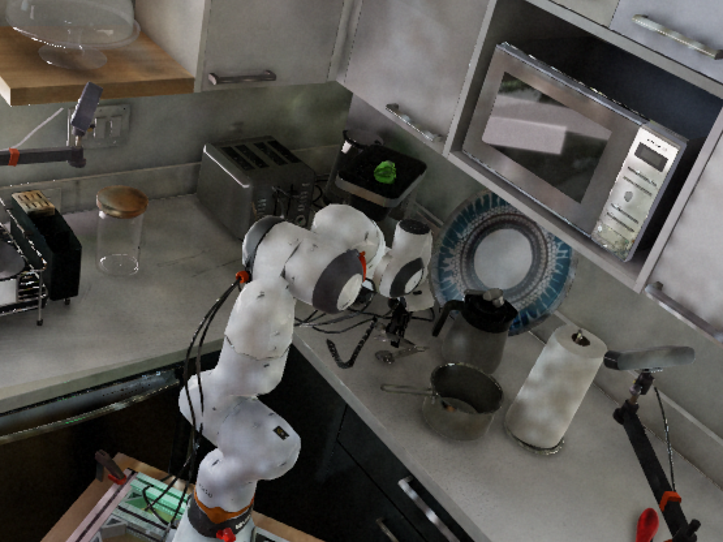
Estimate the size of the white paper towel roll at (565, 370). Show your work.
True size: about 29.6 cm
Edge pixels: (524, 441), (588, 331)
Size in pixels = sqrt((588 - 524)^2 + (441 - 331)^2) = 127 px
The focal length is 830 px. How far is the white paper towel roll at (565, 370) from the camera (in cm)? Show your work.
Depth = focal length * true size / size in pixels = 830 * 29.6 / 127 = 193.4 cm
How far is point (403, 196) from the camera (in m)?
2.120
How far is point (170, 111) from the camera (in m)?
2.326
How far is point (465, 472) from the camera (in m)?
1.807
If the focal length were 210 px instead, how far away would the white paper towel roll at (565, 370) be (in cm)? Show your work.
Depth = focal length * true size / size in pixels = 210 * 29.6 / 127 = 48.9 cm
